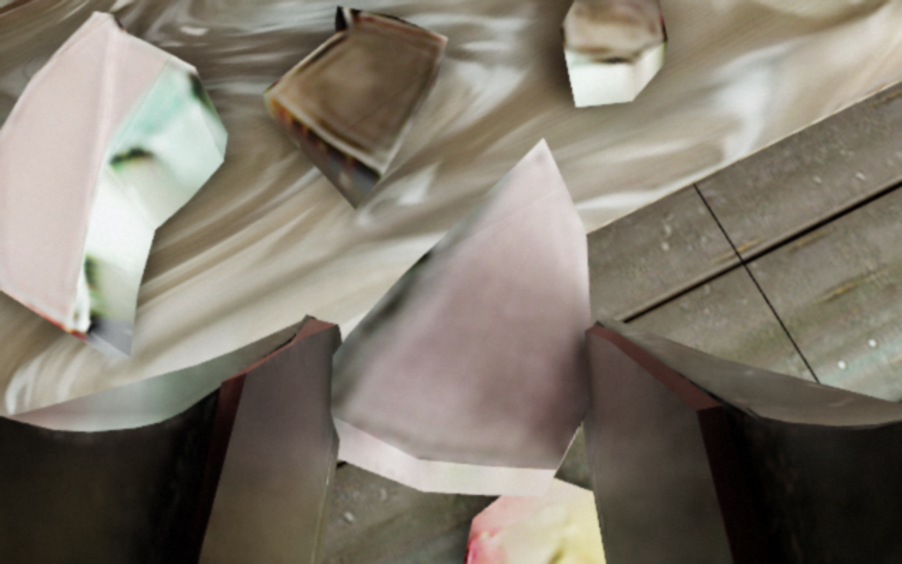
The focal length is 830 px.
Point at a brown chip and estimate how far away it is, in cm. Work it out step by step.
Position in the image: (354, 119)
Edge pixels: (305, 155), (418, 25)
Apparent size = sqrt((418 - 305)^2 + (155 - 25)^2) = 172 px
Real size: about 4.0 cm
Distance from the camera = focal length * real size / apparent size = 830 * 4.0 / 172 = 19.3 cm
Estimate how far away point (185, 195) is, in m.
0.187
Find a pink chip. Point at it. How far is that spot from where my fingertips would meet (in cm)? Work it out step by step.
Where the fingertips would meet: pixel (456, 313), depth: about 12.3 cm
Pink chip: pixel (406, 394), depth: about 12.0 cm
Ahead = object depth - fingertip depth = 12.0 - 12.3 = -0.3 cm
Right of the fingertips: about -0.7 cm
Down from the fingertips: about 1.1 cm
Distance = sqrt(ahead^2 + right^2 + down^2) = sqrt((-0.3)^2 + (-0.7)^2 + 1.1^2) = 1.3 cm
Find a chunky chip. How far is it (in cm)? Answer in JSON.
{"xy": [606, 52], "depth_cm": 18.2}
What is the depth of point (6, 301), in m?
0.184
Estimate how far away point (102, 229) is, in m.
0.171
